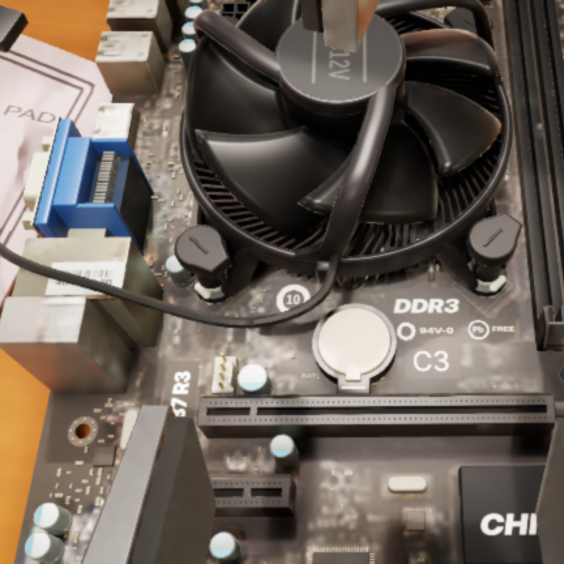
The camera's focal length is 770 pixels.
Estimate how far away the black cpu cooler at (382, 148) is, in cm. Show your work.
Physical size: about 8.9 cm
Edges: (180, 154), (511, 145)
Size in the image = sqrt((511 - 180)^2 + (154 - 145)^2) = 331 px
Depth = focal length * physical size / size in the image = 770 * 8.9 / 331 = 20.7 cm
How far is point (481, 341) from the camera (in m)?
0.210
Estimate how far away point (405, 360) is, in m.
0.208
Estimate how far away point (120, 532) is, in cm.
9.2
